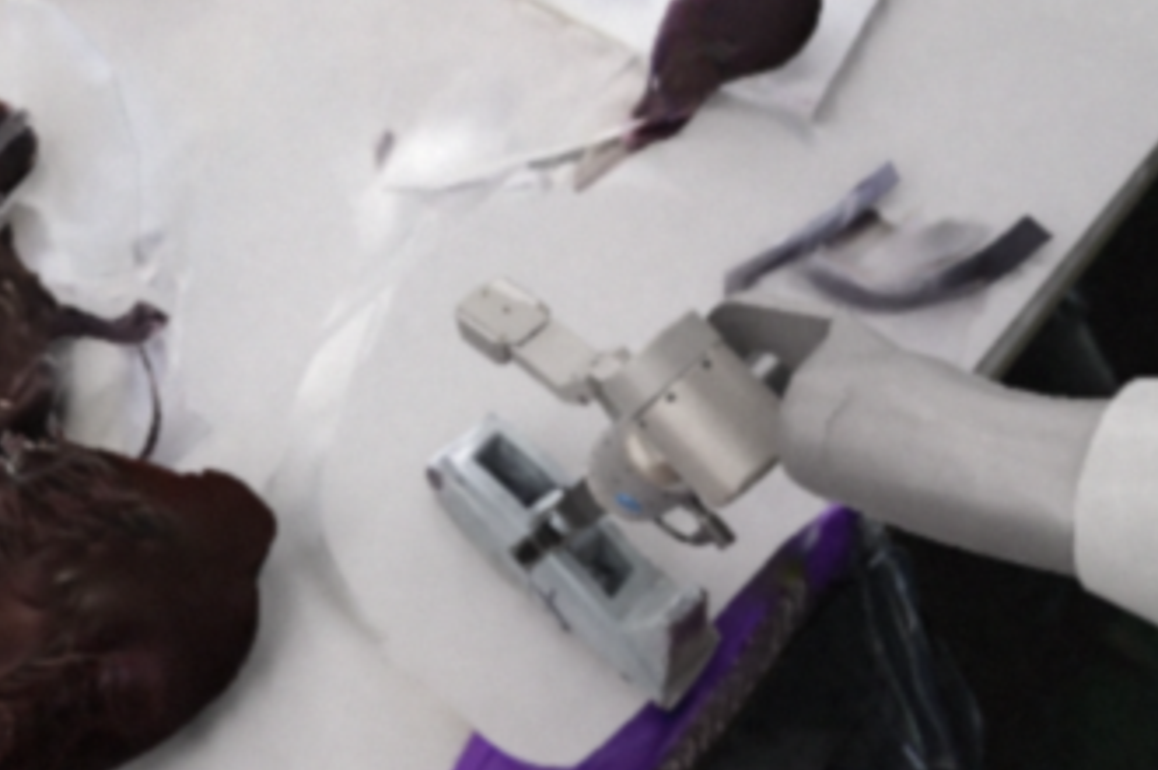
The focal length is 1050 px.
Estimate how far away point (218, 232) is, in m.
1.071
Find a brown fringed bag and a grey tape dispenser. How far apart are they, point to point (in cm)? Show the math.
Brown fringed bag: pixel (57, 544), depth ≈ 75.7 cm
Grey tape dispenser: pixel (624, 628), depth ≈ 72.1 cm
Difference in the image plane ≈ 40.3 cm
Depth difference = 75.7 − 72.1 = 3.6 cm
Total distance = √(difference in the image plane² + depth difference²) = √(40.3² + 3.6²) = 40.5 cm
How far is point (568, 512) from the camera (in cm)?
65.0
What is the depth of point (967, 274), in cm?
90.3
